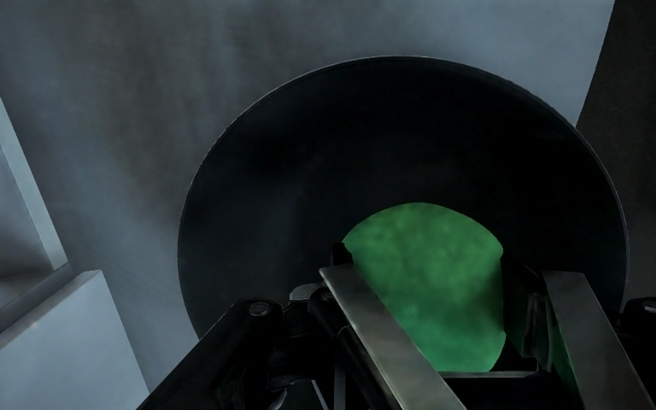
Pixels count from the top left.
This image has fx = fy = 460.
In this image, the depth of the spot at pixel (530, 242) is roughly 214 millimetres.
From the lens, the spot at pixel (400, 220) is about 152 millimetres away.
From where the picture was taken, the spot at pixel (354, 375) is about 92 millimetres away.
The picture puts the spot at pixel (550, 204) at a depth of 198 millimetres.
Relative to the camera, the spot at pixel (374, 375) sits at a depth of 84 millimetres.
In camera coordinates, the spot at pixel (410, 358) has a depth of 84 millimetres.
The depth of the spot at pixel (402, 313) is 141 millimetres.
